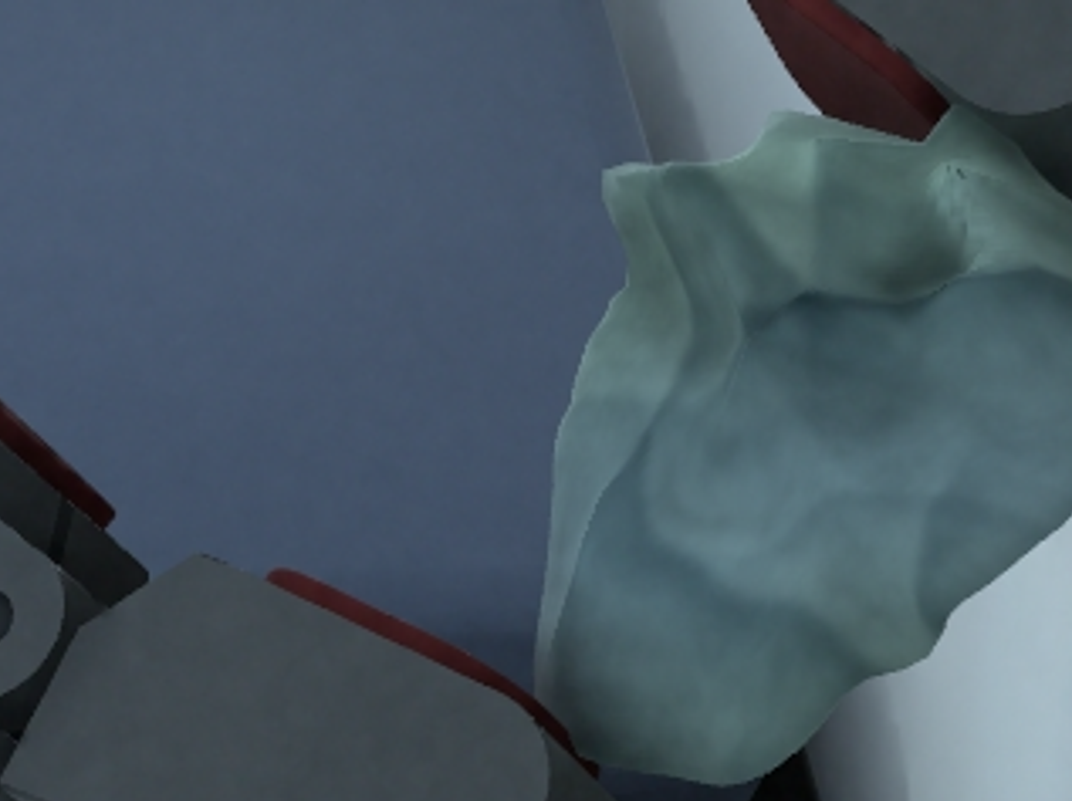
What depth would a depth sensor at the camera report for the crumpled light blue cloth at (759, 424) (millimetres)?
329
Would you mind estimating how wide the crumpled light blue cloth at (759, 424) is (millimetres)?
62
